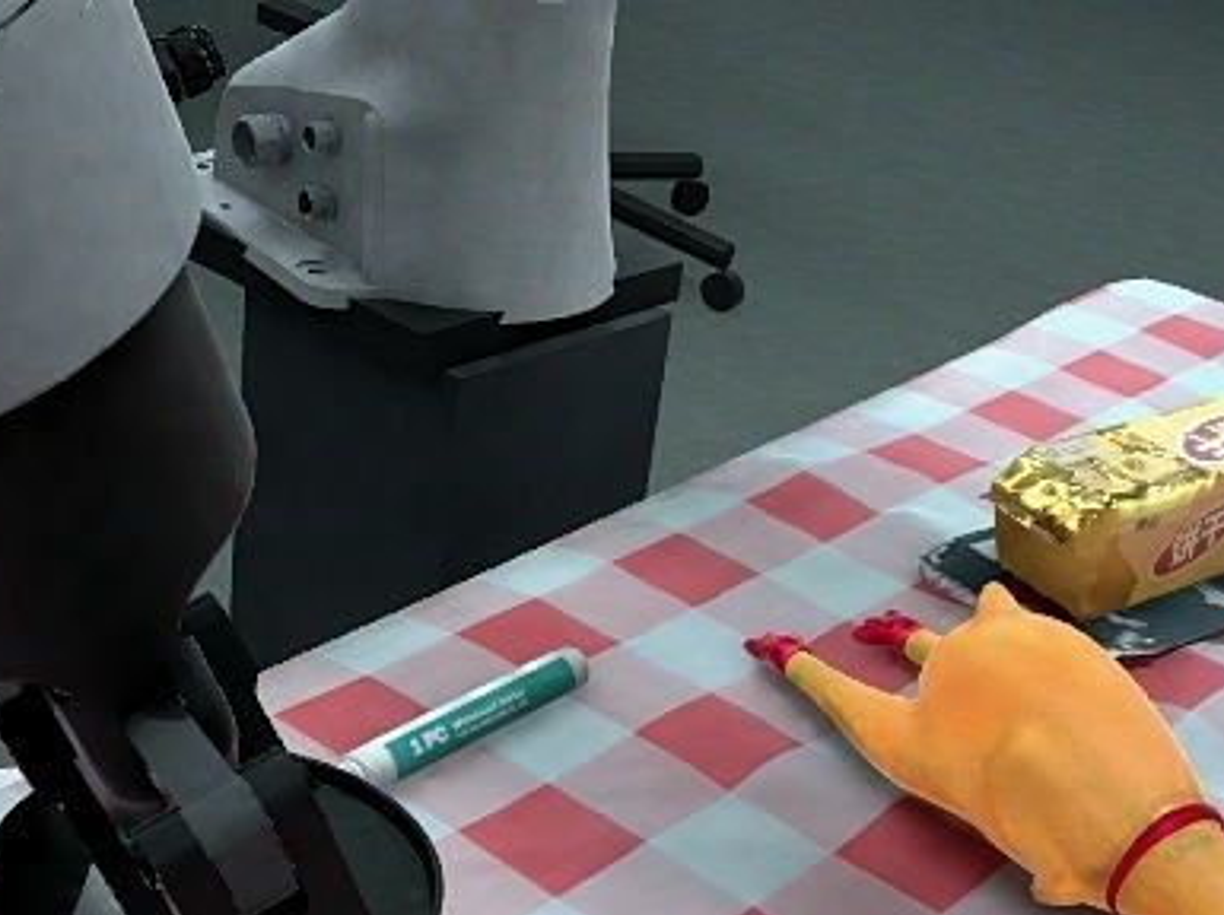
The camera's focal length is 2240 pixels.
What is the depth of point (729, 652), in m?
0.787
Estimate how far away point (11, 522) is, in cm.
30.5
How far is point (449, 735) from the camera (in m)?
0.698
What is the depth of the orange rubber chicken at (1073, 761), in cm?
69.8
